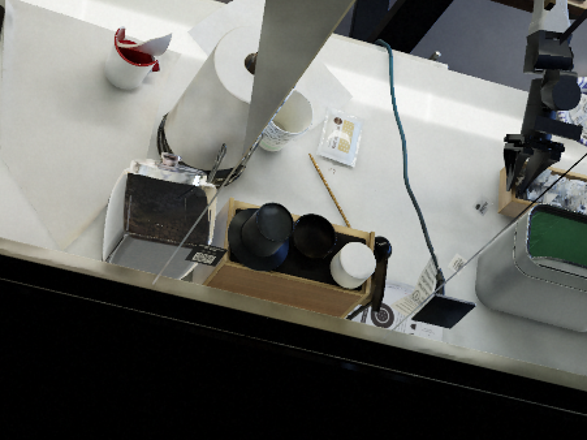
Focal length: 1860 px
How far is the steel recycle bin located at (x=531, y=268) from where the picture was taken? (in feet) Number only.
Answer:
10.4
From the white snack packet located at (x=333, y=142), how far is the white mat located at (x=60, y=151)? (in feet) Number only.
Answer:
1.6
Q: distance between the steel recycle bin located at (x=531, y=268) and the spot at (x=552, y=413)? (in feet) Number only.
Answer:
0.8
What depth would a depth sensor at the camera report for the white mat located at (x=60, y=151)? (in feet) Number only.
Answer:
10.4
